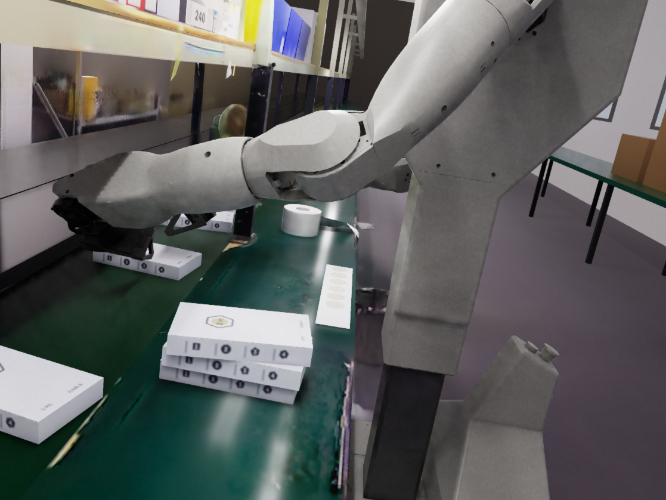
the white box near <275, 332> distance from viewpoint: 800 millimeters
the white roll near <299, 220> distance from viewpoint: 1574 millimeters
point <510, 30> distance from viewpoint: 794 millimeters
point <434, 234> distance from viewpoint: 1111 millimeters
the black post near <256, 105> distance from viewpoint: 1368 millimeters
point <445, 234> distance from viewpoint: 1110 millimeters
